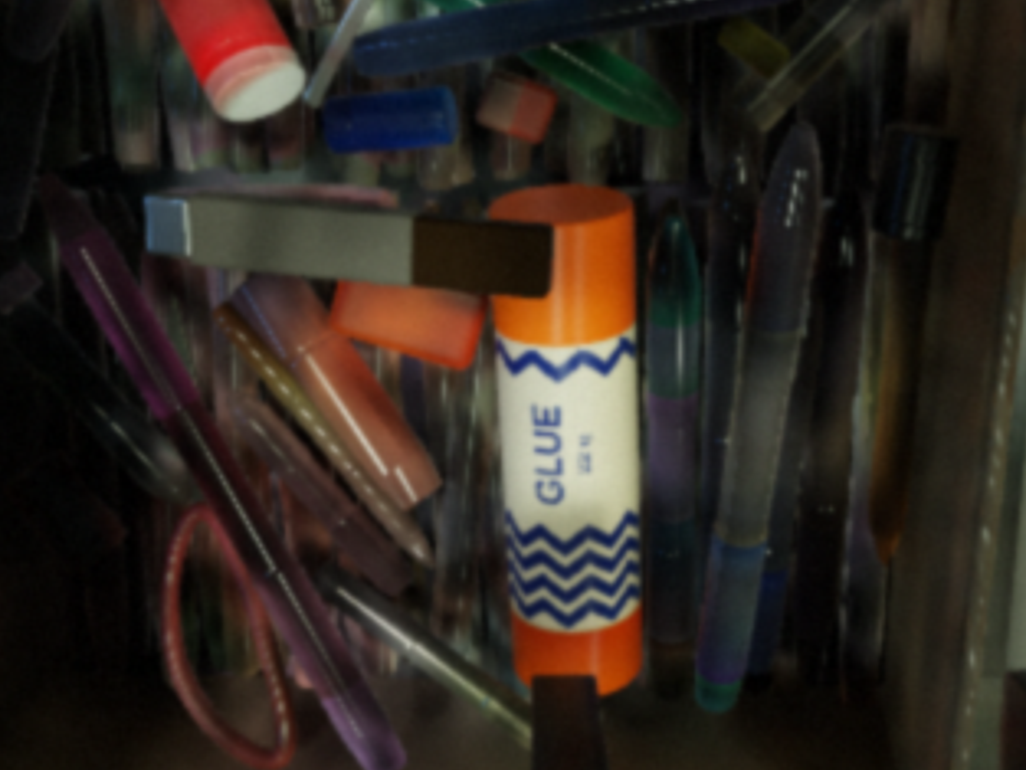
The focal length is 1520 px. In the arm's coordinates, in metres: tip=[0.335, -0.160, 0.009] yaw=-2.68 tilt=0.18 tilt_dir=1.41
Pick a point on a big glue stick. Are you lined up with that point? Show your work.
Big glue stick: pixel (591, 453)
Going straight down, the gripper lands at: (747, 432)
Offset right in the picture ≈ -0.027 m
Offset up in the picture ≈ -0.008 m
Picture right, in the arm's axes = (cos(yaw), sin(yaw)) = (cos(-2.68), sin(-2.68)) = (-0.895, -0.445)
Picture up, in the arm's axes = (-sin(yaw), cos(yaw)) = (0.445, -0.895)
Move = offset right · picture right + offset up · picture up = -0.027 · (-0.895, -0.445) + (-0.008) · (0.445, -0.895) = (0.021, 0.019) m
Target = tip + move = (0.335, -0.160) + (0.021, 0.019) = (0.356, -0.141) m
Length of the move = √(0.021² + 0.019²) = 0.028 m
Lined up (within 0.02 m)? 0.028 ≥ 0.02, so no
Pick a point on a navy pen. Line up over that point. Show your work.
Navy pen: pixel (660, 4)
Going straight down, the gripper lands at: (747, 432)
Offset right in the picture ≈ -0.016 m
Offset up in the picture ≈ 0.073 m
Picture right, in the arm's axes = (cos(yaw), sin(yaw)) = (cos(-2.68), sin(-2.68)) = (-0.895, -0.445)
Picture up, in the arm's axes = (-sin(yaw), cos(yaw)) = (0.445, -0.895)
Move = offset right · picture right + offset up · picture up = -0.016 · (-0.895, -0.445) + 0.073 · (0.445, -0.895) = (0.047, -0.058) m
Target = tip + move = (0.335, -0.160) + (0.047, -0.058) = (0.382, -0.218) m
Length of the move = √(0.047² + (-0.058)²) = 0.075 m
Already lined up (within 0.02 m)? 0.075 ≥ 0.02, so no
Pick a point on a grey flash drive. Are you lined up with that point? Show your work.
Grey flash drive: pixel (273, 244)
Going straight down, the gripper lands at: (747, 432)
Offset right in the picture ≈ -0.083 m
Offset up in the picture ≈ 0.031 m
Picture right, in the arm's axes = (cos(yaw), sin(yaw)) = (cos(-2.68), sin(-2.68)) = (-0.895, -0.445)
Picture up, in the arm's axes = (-sin(yaw), cos(yaw)) = (0.445, -0.895)
Move = offset right · picture right + offset up · picture up = -0.083 · (-0.895, -0.445) + 0.031 · (0.445, -0.895) = (0.088, 0.009) m
Target = tip + move = (0.335, -0.160) + (0.088, 0.009) = (0.423, -0.151) m
Length of the move = √(0.088² + 0.009²) = 0.088 m
Lined up (within 0.02 m)? 0.088 ≥ 0.02, so no
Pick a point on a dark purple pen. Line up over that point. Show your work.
Dark purple pen: pixel (267, 568)
Going straight down, the gripper lands at: (747, 432)
Offset right in the picture ≈ -0.086 m
Offset up in the picture ≈ -0.029 m
Picture right, in the arm's axes = (cos(yaw), sin(yaw)) = (cos(-2.68), sin(-2.68)) = (-0.895, -0.445)
Picture up, in the arm's axes = (-sin(yaw), cos(yaw)) = (0.445, -0.895)
Move = offset right · picture right + offset up · picture up = -0.086 · (-0.895, -0.445) + (-0.029) · (0.445, -0.895) = (0.064, 0.064) m
Target = tip + move = (0.335, -0.160) + (0.064, 0.064) = (0.399, -0.096) m
Length of the move = √(0.064² + 0.064²) = 0.091 m
Already lined up (within 0.02 m)? 0.091 ≥ 0.02, so no
